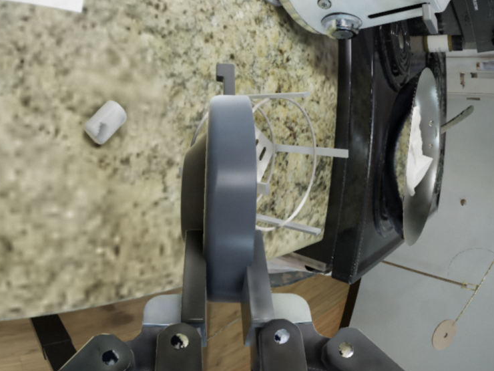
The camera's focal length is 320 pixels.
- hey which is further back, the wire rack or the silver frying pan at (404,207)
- My answer is the silver frying pan.
